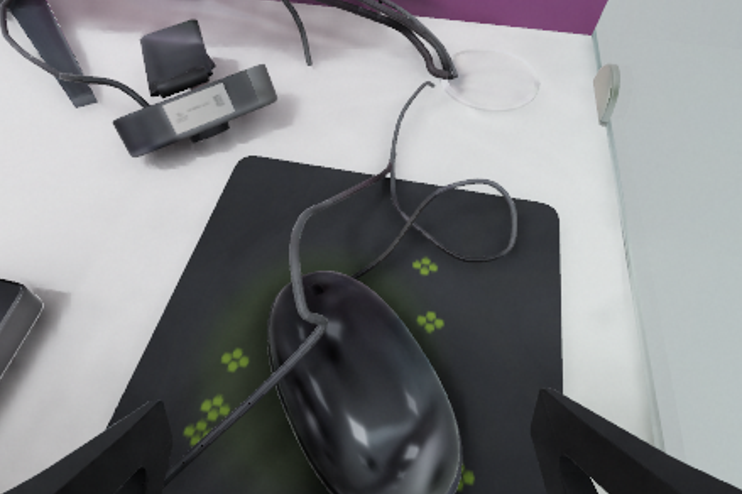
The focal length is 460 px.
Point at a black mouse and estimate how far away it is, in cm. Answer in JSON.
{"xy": [404, 461], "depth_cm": 15.1}
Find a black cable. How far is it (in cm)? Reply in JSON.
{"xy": [60, 75], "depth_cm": 26.9}
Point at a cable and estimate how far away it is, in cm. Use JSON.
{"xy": [293, 362], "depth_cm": 15.2}
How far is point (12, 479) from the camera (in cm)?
17.9
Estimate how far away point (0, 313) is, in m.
0.195
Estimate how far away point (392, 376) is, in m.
0.162
